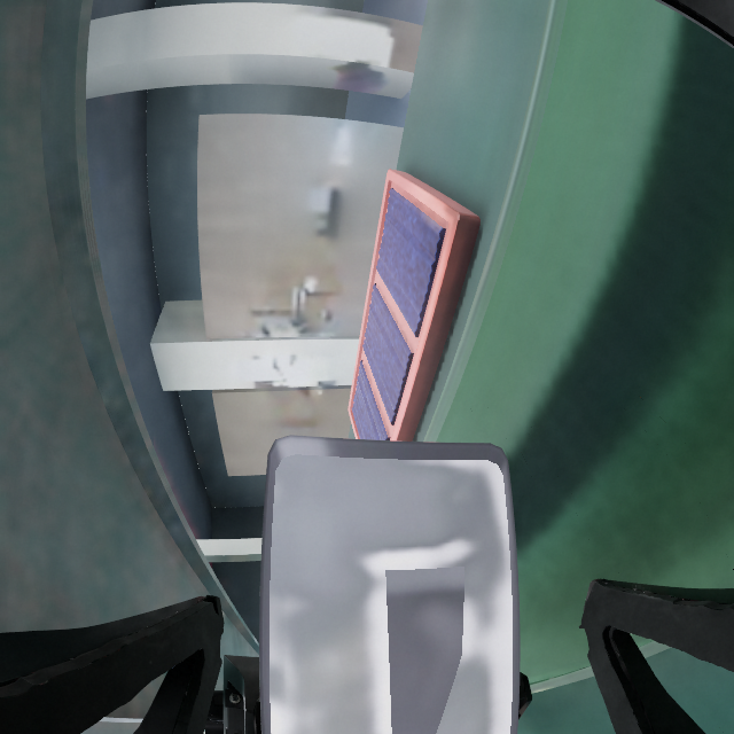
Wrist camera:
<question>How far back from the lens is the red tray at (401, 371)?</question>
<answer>589 millimetres</answer>
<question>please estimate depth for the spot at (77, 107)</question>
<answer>180 millimetres</answer>
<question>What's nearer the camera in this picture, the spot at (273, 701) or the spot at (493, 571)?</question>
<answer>the spot at (273, 701)</answer>
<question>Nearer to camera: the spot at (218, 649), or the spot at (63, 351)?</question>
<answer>the spot at (218, 649)</answer>
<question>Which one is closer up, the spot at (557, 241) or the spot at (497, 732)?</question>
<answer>the spot at (497, 732)</answer>
